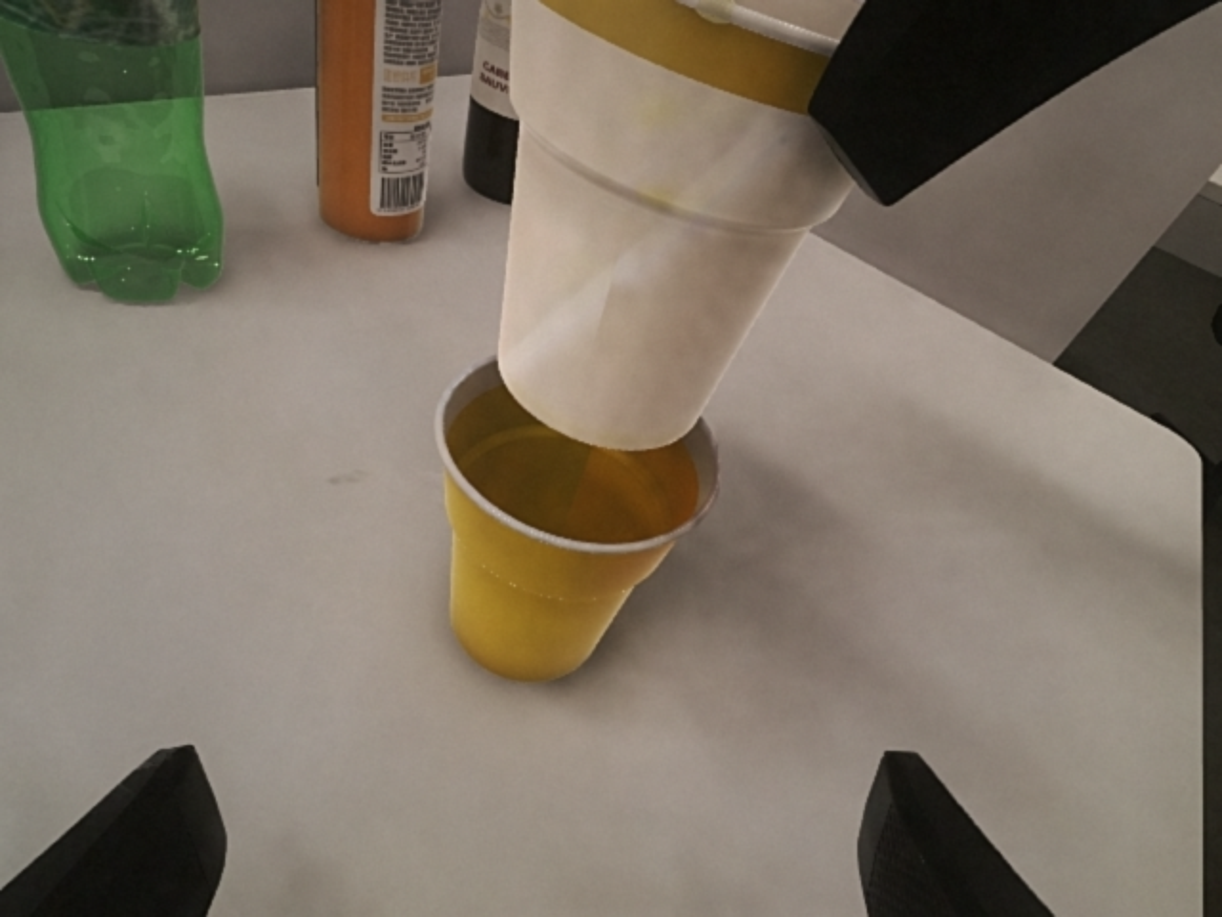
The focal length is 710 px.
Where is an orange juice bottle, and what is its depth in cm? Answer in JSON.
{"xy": [373, 75], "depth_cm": 30.7}
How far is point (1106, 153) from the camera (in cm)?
42.8
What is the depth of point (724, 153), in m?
0.095
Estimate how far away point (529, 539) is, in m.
0.153
